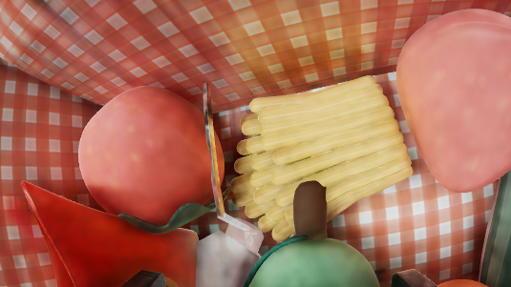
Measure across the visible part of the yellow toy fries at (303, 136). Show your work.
Actual size ≈ 4.4 cm
Opposite edges: (286, 95), (337, 214)
Size in the image = √((337 - 286)² + (214 - 95)²) = 129 px
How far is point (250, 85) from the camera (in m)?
0.095
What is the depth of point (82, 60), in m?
0.067
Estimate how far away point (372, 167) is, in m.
0.076
